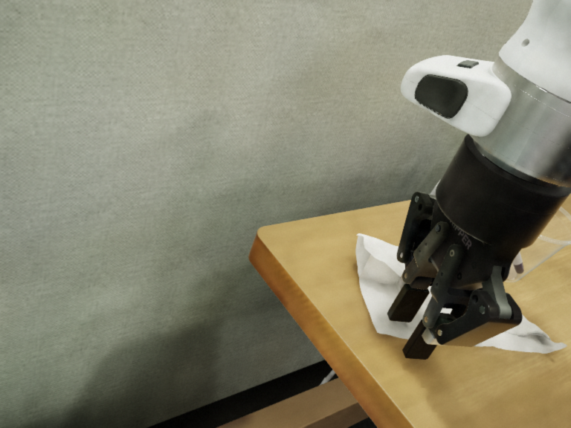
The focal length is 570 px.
1. How much distance separates the camera from pixel x=340, y=193 in cm?
74.3
2. Estimate how far from the lens pixel x=426, y=346 is. [cm]
43.9
3. What's the camera's distance to pixel x=450, y=94 in cm?
34.8
4. Is pixel x=77, y=22 out past 20 cm from the camera? Return a boolean.
true
5. What is the distance between the camera and pixel x=231, y=4 in cm?
48.8
6. Depth reading at pixel x=447, y=289 in cm?
40.1
7. From this vantage point, how far off is pixel x=545, y=222 in cm?
36.1
